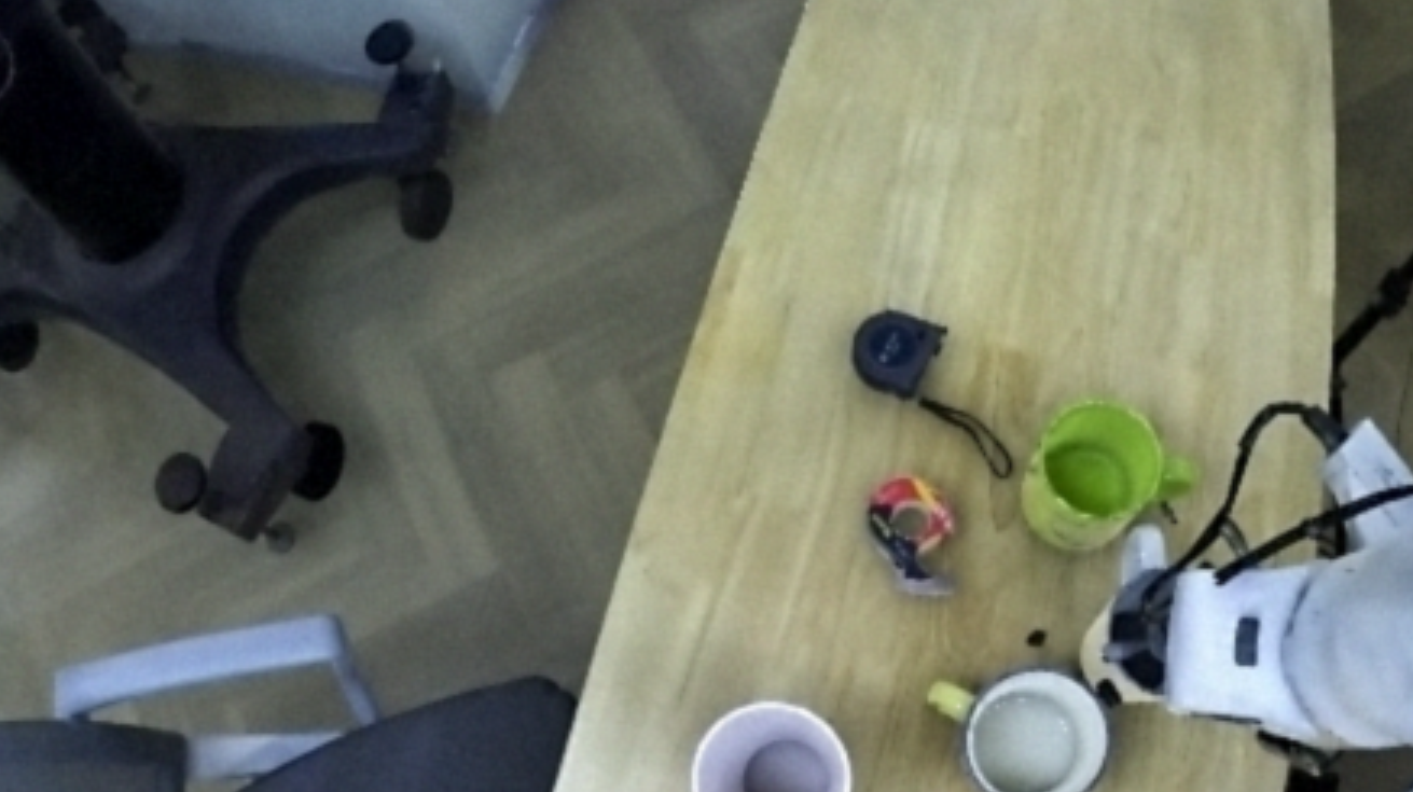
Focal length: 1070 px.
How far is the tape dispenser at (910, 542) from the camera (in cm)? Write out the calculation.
Real size ≈ 8.7 cm
Endpoints: (907, 475), (913, 594)
Apparent size = √((913 - 907)² + (594 - 475)²) = 119 px
Depth = focal length × real size / apparent size = 1070 × 8.7 / 119 = 78.2 cm
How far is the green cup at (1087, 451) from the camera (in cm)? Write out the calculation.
Real size ≈ 8.7 cm
Endpoints: (1063, 410), (1128, 520)
Apparent size = √((1128 - 1063)² + (520 - 410)²) = 128 px
Depth = focal length × real size / apparent size = 1070 × 8.7 / 128 = 72.7 cm
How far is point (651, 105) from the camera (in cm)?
178.5
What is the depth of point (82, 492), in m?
1.492
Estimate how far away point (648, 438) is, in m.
1.519
